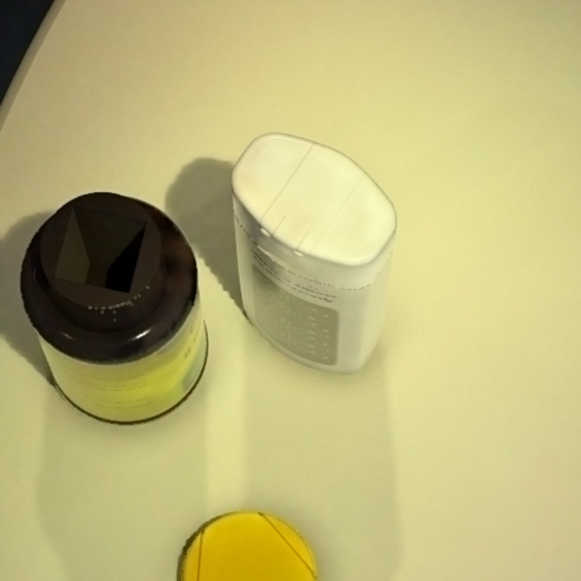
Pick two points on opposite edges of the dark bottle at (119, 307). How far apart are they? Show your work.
Actual span ~ 4.8 cm
Edges: (39, 340), (198, 275)
Span in pixels = sqrt((198 - 39)**2 + (340 - 275)**2) = 172 px
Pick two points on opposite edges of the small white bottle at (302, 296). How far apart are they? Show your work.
Actual span ~ 4.5 cm
Edges: (239, 280), (384, 318)
Span in pixels = sqrt((384 - 239)**2 + (318 - 280)**2) = 150 px
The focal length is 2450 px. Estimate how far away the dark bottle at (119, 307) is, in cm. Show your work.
Depth = focal length * actual span / span in pixels = 2450 * 4.8 / 172 = 68.4 cm
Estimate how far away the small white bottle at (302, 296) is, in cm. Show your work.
Depth = focal length * actual span / span in pixels = 2450 * 4.5 / 150 = 73.5 cm
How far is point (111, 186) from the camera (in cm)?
78.3
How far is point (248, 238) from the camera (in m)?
0.68
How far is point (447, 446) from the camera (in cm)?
76.1
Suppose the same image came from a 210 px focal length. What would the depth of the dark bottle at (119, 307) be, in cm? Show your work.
Depth = focal length * actual span / span in pixels = 210 * 4.8 / 172 = 5.9 cm
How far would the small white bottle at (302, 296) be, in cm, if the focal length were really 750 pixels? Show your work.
Depth = focal length * actual span / span in pixels = 750 * 4.5 / 150 = 22.5 cm
